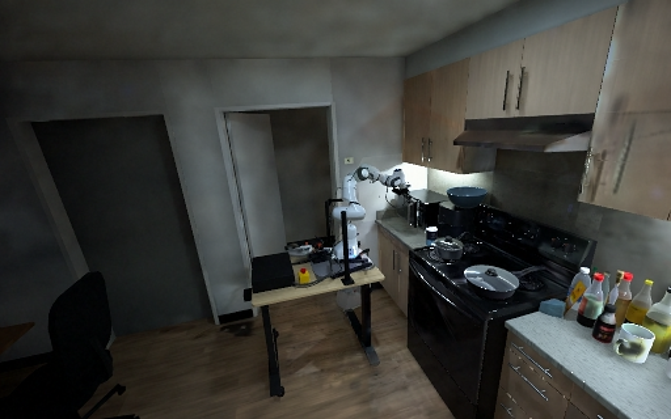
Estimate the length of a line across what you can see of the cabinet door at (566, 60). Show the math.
Physical span: about 37.9 cm
Edge pixels: (523, 55), (605, 65)
Span in the image = sqrt((605 - 523)^2 + (65 - 55)^2) = 83 px
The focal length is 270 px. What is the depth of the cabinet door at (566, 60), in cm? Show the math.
Distance = focal length * physical span / span in the image = 270 * 37.9 / 83 = 123.3 cm
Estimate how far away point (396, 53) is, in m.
2.268
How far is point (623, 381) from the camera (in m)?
1.008
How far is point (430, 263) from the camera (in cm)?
181.0
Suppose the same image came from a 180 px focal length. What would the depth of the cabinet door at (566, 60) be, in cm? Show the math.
Distance = focal length * physical span / span in the image = 180 * 37.9 / 83 = 82.2 cm
